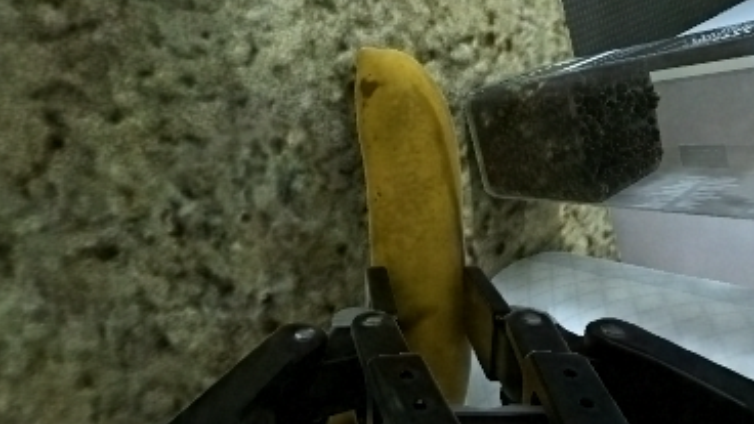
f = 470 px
The lateral shift required before the jaws line up with the black pepper container located at (556, 130) is 0.057 m to the right.
In the gripper's forward direction, the gap from the tips to the black pepper container located at (556, 130) measures 0.030 m.
